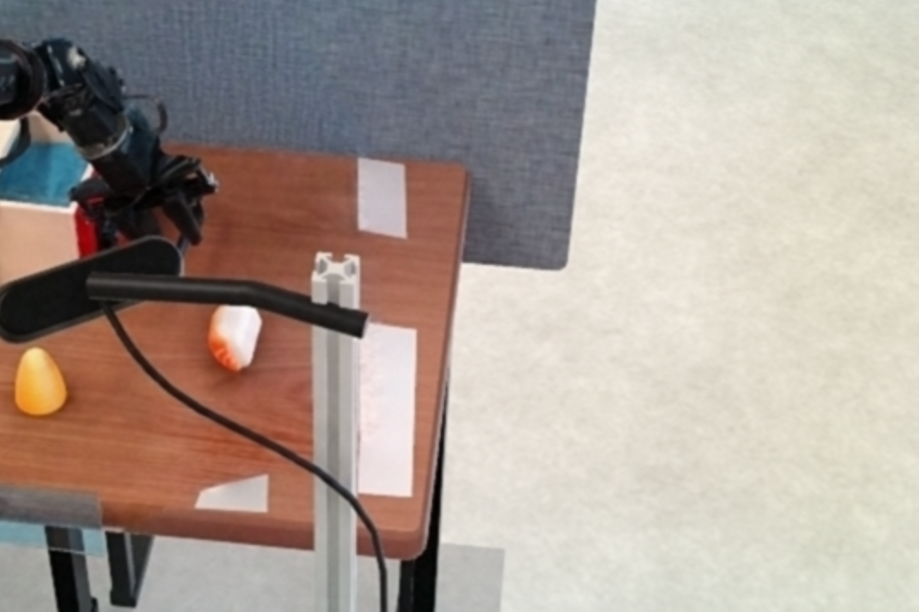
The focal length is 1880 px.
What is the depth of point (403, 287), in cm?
139.8
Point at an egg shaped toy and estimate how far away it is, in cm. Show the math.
Location: (35, 367)
Endpoints: (15, 381), (63, 381)
Size in the image = 63 - 15 = 48 px
Physical size ≈ 3.2 cm
Distance = focal length × physical size / size in the image = 1880 × 3.2 / 48 = 125.3 cm
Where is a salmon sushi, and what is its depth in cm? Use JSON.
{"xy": [245, 324], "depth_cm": 132.6}
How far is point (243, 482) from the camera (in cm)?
125.4
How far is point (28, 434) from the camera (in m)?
1.284
